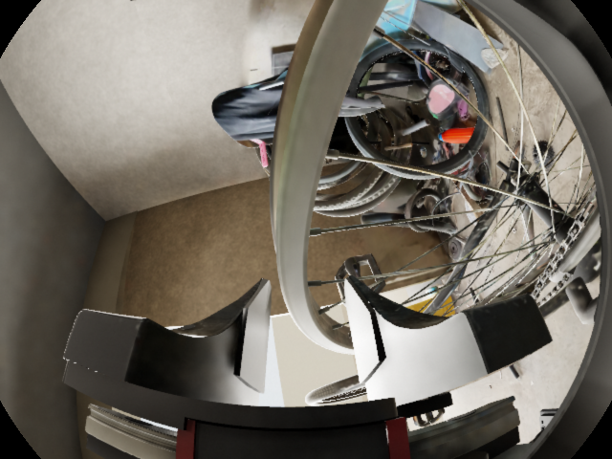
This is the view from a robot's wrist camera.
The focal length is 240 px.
### From the camera, how far is the bicycle located at (572, 233) in centimeters? No need to be exact. Say it as you would aloud.
Nine centimetres

### Find the depth of the surface at (145, 308). Use centimeters. No need to be exact. Say it as you would aloud.
One hundred thirty-five centimetres

### Would you say the surface at (218, 235) lies more than 69 centimetres from where the camera is?
Yes

### how far away is the long grey strip located at (449, 30) from the camera in this shot
Use centimeters. No need to be exact. Say it as you would aloud.
Sixty-four centimetres

### Between the surface at (280, 123) and the surface at (464, 402), which is at greater depth?
The surface at (464, 402)

### Is the surface at (236, 101) nearer the camera than the surface at (267, 199) is?
Yes

### i need the depth for the surface at (426, 241)
Use centimeters. No need to be exact. Say it as you would aloud.
One hundred forty-three centimetres

### How much is the distance from the long grey strip located at (449, 30) to the bicycle located at (572, 233) in centimeters? No need to be exact. Say it as you would aloud.
One hundred nine centimetres

